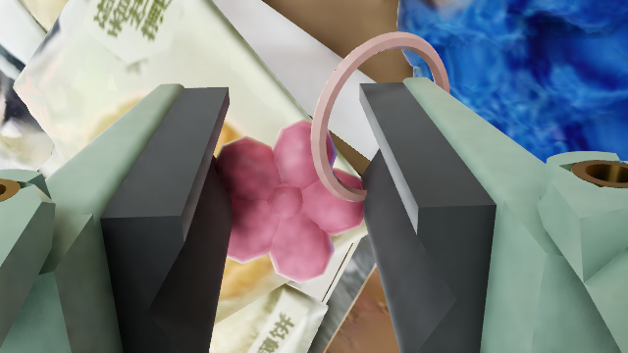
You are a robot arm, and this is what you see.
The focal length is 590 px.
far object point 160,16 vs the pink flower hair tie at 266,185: point 160,16
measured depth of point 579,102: 19.6 centimeters
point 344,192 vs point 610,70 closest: point 344,192
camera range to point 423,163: 6.6 centimeters
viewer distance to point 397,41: 9.1 centimeters
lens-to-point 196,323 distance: 6.7 centimeters
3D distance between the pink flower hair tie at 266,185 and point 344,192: 1.3 centimeters
